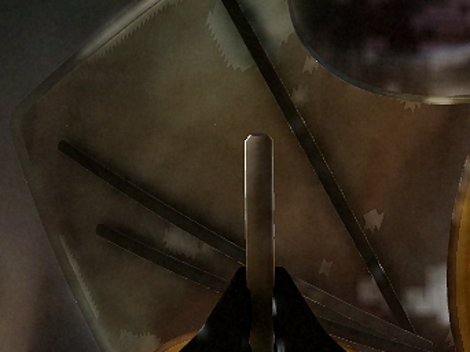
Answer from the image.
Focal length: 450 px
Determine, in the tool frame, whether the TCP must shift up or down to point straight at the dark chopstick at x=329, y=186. Down.
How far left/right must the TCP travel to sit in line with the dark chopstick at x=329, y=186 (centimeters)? 3.1 centimeters to the right.
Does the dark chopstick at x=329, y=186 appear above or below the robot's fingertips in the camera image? Above.
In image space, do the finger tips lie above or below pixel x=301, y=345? Above.
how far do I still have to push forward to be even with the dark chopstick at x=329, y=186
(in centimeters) Roughly 9.5 centimeters.
